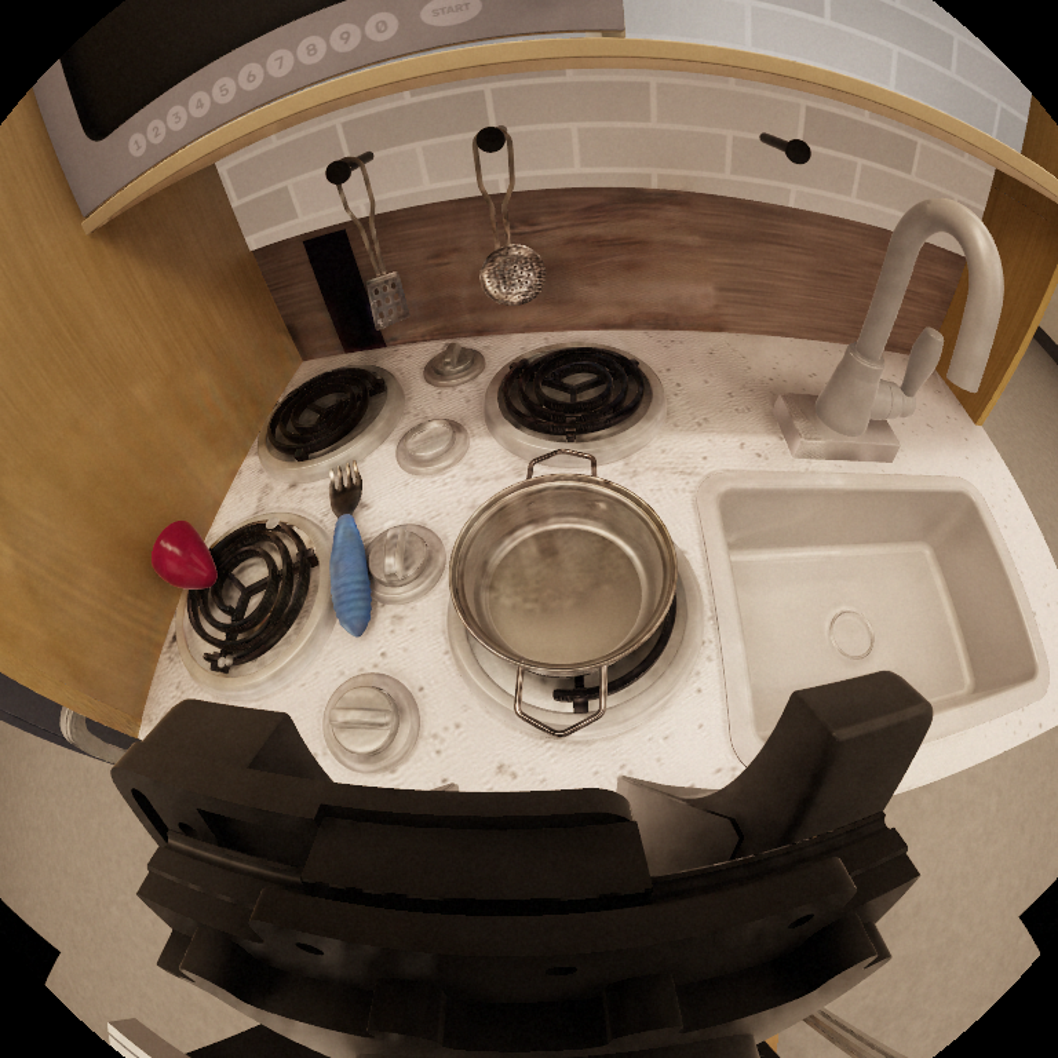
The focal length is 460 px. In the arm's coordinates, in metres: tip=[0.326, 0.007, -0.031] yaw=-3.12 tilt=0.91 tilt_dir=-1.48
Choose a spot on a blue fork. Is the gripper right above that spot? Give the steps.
Blue fork: at (354, 606)
Going straight down, the gripper lands at: (548, 795)
Gap right in the image ≈ -0.099 m
Gap up in the image ≈ 0.096 m
Image right, in the arm's axes = (cos(yaw), sin(yaw)) = (cos(-3.12), sin(-3.12)) = (-1.000, -0.022)
Image up, in the arm's axes = (-sin(yaw), cos(yaw)) = (0.022, -1.000)
Move = gap right * image right + gap up * image up = -0.099 * (-1.000, -0.022) + 0.096 * (0.022, -1.000) = (0.101, -0.094) m
New position = tip + move = (0.326, 0.007) + (0.101, -0.094) = (0.427, -0.087) m
Distance to move = sqrt(0.101^2 + (-0.094)^2) = 0.138 m
Lined up (within 0.02 m)? 0.138 >= 0.02, so no
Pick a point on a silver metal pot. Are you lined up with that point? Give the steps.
Silver metal pot: at (540, 540)
Going straight down, the gripper lands at: (548, 795)
Gap right in the image ≈ 0.004 m
Gap up in the image ≈ 0.124 m
Image right, in the arm's axes = (cos(yaw), sin(yaw)) = (cos(-3.12), sin(-3.12)) = (-1.000, -0.022)
Image up, in the arm's axes = (-sin(yaw), cos(yaw)) = (0.022, -1.000)
Move = gap right * image right + gap up * image up = 0.004 * (-1.000, -0.022) + 0.124 * (0.022, -1.000) = (-0.001, -0.124) m
New position = tip + move = (0.326, 0.007) + (-0.001, -0.124) = (0.325, -0.117) m
Distance to move = sqrt((-0.001)^2 + (-0.124)^2) = 0.124 m
Lined up (within 0.02 m)? 0.124 >= 0.02, so no
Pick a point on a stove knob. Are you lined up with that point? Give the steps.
Stove knob: at (361, 734)
Going straight down, the gripper lands at: (548, 795)
Gap right in the image ≈ -0.087 m
Gap up in the image ≈ 0.027 m
Image right, in the arm's axes = (cos(yaw), sin(yaw)) = (cos(-3.12), sin(-3.12)) = (-1.000, -0.022)
Image up, in the arm's axes = (-sin(yaw), cos(yaw)) = (0.022, -1.000)
Move = gap right * image right + gap up * image up = -0.087 * (-1.000, -0.022) + 0.027 * (0.022, -1.000) = (0.088, -0.025) m
New position = tip + move = (0.326, 0.007) + (0.088, -0.025) = (0.414, -0.018) m
Distance to move = sqrt(0.088^2 + (-0.025)^2) = 0.091 m
Lined up (within 0.02 m)? 0.091 >= 0.02, so no
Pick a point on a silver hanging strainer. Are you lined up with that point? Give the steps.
Silver hanging strainer: at (525, 296)
Going straight down, the gripper lands at: (548, 795)
Gap right in the image ≈ 0.006 m, after correcting for the viewing angle (in raw pixels, the point is left of the landing spot)
Gap up in the image ≈ 0.305 m
Image right, in the arm's axes = (cos(yaw), sin(yaw)) = (cos(-3.12), sin(-3.12)) = (-1.000, -0.022)
Image up, in the arm's axes = (-sin(yaw), cos(yaw)) = (0.022, -1.000)
Move = gap right * image right + gap up * image up = 0.006 * (-1.000, -0.022) + 0.305 * (0.022, -1.000) = (0.001, -0.305) m
New position = tip + move = (0.326, 0.007) + (0.001, -0.305) = (0.327, -0.298) m
Distance to move = sqrt(0.001^2 + (-0.305)^2) = 0.305 m
Lined up (within 0.02 m)? 0.305 >= 0.02, so no
